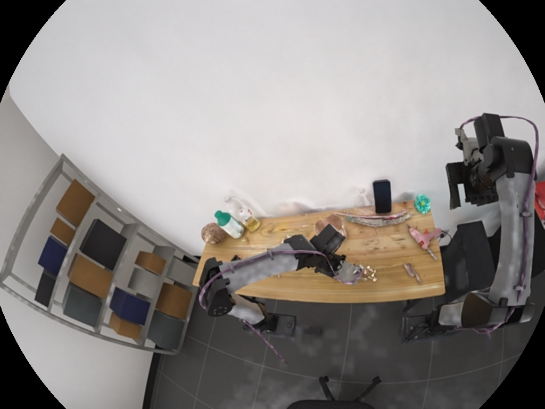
Prompt: What is the depth separation between the pink glue gun at (425, 236) and the black phone at (386, 207), the farther of the two?
Response: I'd say 0.148 meters.

Prompt: Under 1 meter from the camera, the silver glitter tinsel strands at (381, 223)? (Y/N)
Response: Y

Prompt: How far does the clear plastic bottle at (360, 201) lie from the point of view of this shot?
Response: Its depth is about 0.753 meters.

Prompt: Looking at this photo, what's the depth of the spot at (236, 231)?
Response: It's 1.036 meters away.

Prompt: The spot at (266, 350) is further than the spot at (393, 316) by how much?
Response: Estimated 0.239 meters.

